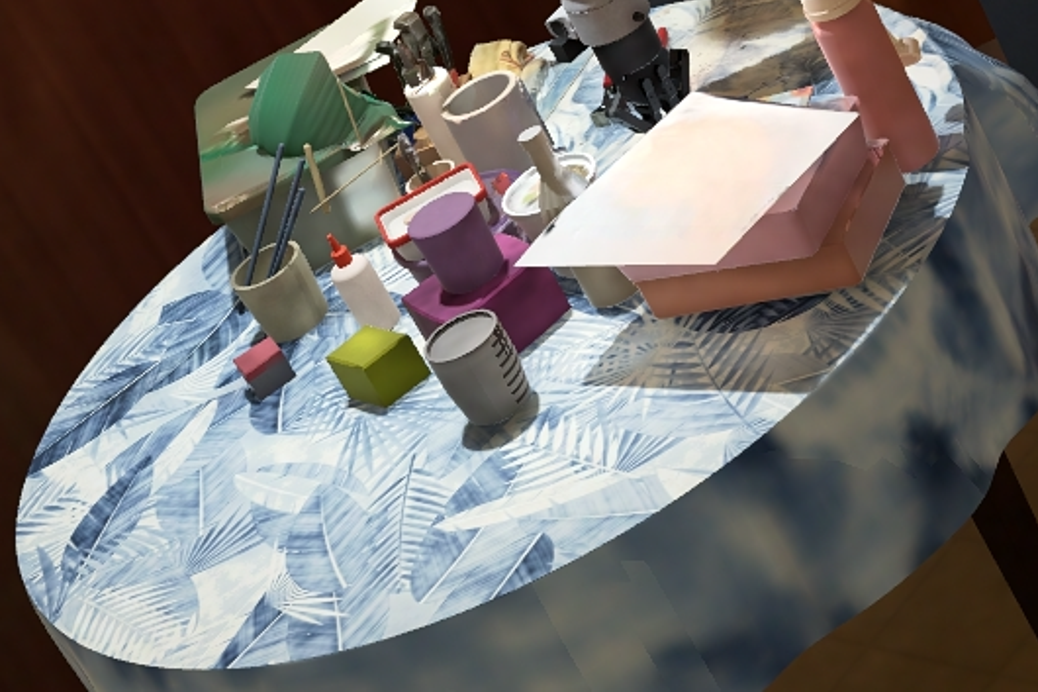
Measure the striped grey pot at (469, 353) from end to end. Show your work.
True size ≈ 12.4 cm
Endpoints: (450, 319), (507, 417)
Size in pixels = √((507 − 450)² + (417 − 319)²) = 113 px
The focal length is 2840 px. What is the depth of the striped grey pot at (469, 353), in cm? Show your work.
Depth = focal length × true size ÷ size in pixels = 2840 × 12.4 ÷ 113 = 311.6 cm
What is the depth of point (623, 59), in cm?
323.0
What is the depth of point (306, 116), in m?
3.474
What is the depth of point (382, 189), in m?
3.529
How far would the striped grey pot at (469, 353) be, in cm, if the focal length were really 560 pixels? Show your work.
Depth = focal length × true size ÷ size in pixels = 560 × 12.4 ÷ 113 = 61.5 cm
